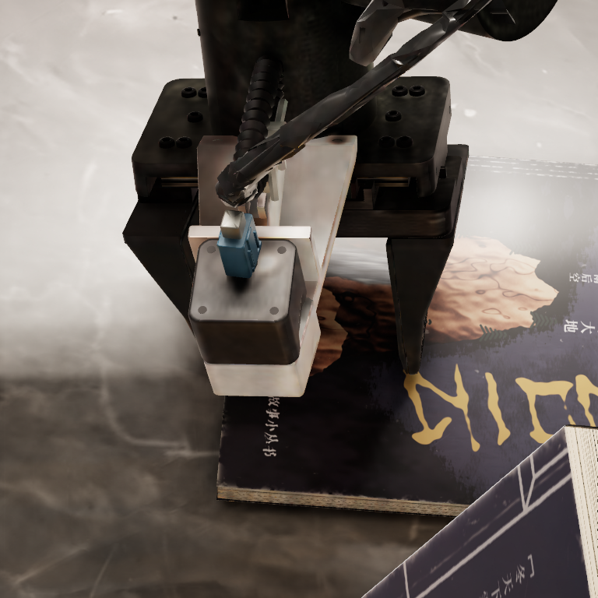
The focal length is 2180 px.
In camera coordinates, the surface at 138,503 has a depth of seventy-nine centimetres.
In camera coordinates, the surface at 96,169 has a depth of eighty-five centimetres.
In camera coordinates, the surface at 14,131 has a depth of eighty-six centimetres.
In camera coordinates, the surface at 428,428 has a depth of seventy-nine centimetres.
